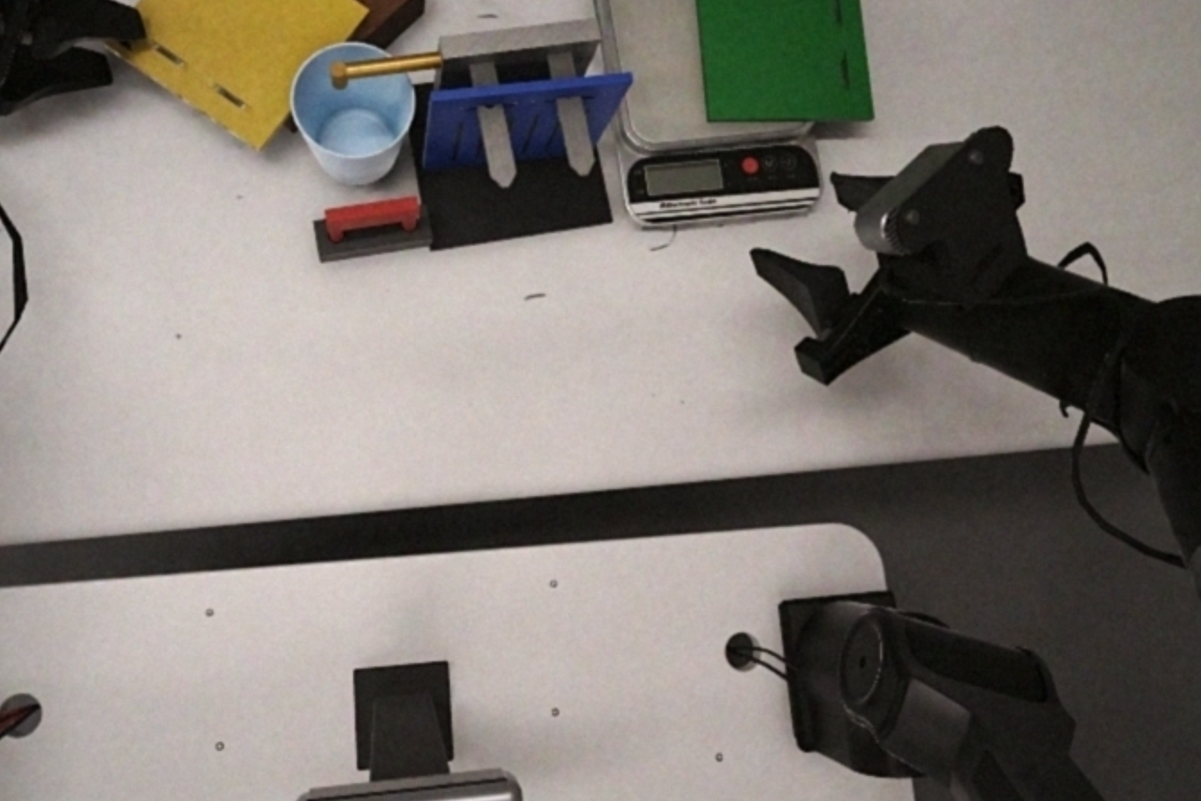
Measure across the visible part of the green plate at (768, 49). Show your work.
Physical size ~ 12.2 cm
Edges: (699, 40), (865, 40)
Size in pixels = 865 - 699 = 166 px
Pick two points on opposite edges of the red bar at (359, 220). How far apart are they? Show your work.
Physical size ~ 5.8 cm
Edges: (326, 226), (419, 212)
Size in pixels = sqrt((419 - 326)**2 + (226 - 212)**2) = 94 px
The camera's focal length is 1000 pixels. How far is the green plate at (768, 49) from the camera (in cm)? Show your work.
Depth = focal length * physical size / size in pixels = 1000 * 12.2 / 166 = 73.5 cm
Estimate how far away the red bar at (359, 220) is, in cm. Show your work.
Depth = focal length * physical size / size in pixels = 1000 * 5.8 / 94 = 61.7 cm
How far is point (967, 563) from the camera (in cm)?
146.6
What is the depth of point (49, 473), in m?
0.627
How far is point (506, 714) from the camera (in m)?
0.641
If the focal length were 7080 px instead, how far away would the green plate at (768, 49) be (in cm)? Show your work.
Depth = focal length * physical size / size in pixels = 7080 * 12.2 / 166 = 520.3 cm
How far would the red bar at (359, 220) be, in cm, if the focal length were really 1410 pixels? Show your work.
Depth = focal length * physical size / size in pixels = 1410 * 5.8 / 94 = 87.0 cm
